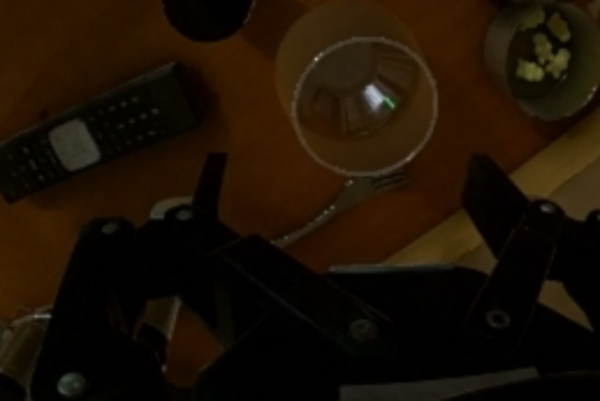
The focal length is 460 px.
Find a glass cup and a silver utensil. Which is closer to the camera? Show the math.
Glass cup: at (357, 103), depth ~ 31.5 cm
Silver utensil: at (350, 188), depth ~ 35.6 cm
Comparison: 31.5 < 35.6
Closer: glass cup
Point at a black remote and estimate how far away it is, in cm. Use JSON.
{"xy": [123, 130], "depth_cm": 30.6}
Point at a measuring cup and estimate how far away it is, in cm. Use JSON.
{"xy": [591, 56], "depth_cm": 28.3}
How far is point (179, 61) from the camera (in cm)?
30.3
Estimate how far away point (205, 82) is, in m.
0.321
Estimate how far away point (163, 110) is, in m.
0.302
